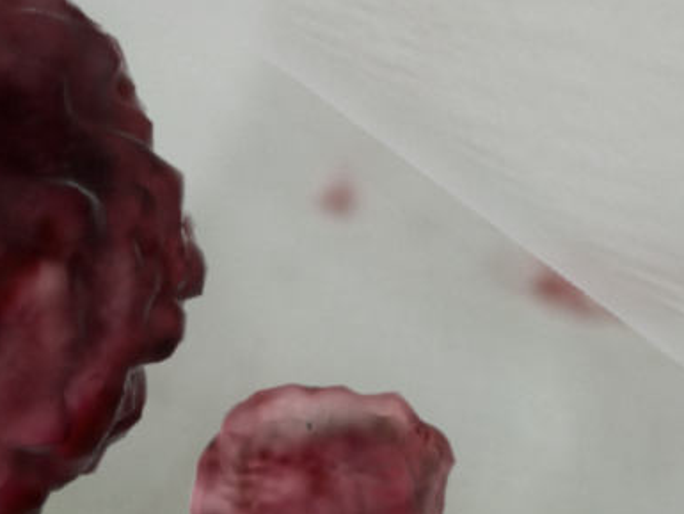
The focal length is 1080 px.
[request] From the camera, how far is point (254, 465), in cm? Answer in JSON.
[reply] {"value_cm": 12.6}
[request] Estimate the distance that separates point (55, 360) and point (0, 130). (Unit: cm) Answer in JSON.
[reply] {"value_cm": 2.4}
[request] Please determine how far apart point (36, 257) and point (254, 465) are. (Unit: cm) Answer in JSON.
[reply] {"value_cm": 3.7}
